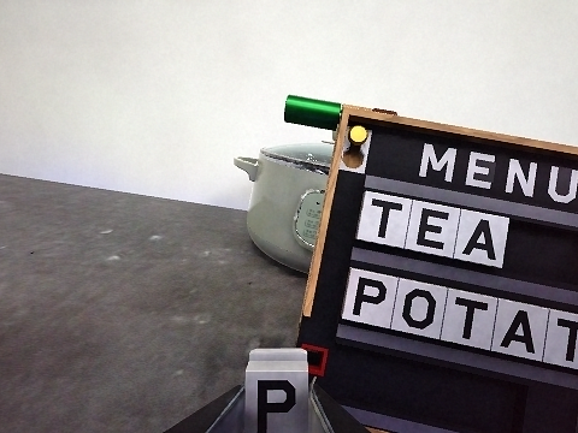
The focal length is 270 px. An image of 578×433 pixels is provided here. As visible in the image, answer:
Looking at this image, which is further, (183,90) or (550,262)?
(183,90)

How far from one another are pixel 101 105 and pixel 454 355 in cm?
63.2

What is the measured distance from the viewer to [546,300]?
12.0cm

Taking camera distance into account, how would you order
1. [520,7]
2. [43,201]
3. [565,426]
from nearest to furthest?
[565,426] → [43,201] → [520,7]

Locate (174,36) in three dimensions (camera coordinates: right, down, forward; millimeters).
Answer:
(-200, -315, 479)

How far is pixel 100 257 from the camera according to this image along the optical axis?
1.004ft

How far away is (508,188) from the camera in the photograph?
0.130m

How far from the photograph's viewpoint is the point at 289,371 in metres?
0.093

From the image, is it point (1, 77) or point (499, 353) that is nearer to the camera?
point (499, 353)

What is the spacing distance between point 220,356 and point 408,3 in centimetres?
61.2

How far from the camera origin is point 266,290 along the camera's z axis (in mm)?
296

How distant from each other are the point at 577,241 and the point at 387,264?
0.094m

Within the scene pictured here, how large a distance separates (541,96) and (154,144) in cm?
76.8

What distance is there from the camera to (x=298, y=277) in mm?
335

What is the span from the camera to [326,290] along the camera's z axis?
0.133 m

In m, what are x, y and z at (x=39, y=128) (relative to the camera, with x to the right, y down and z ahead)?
(-0.466, -0.165, 0.518)

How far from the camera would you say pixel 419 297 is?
0.390 ft
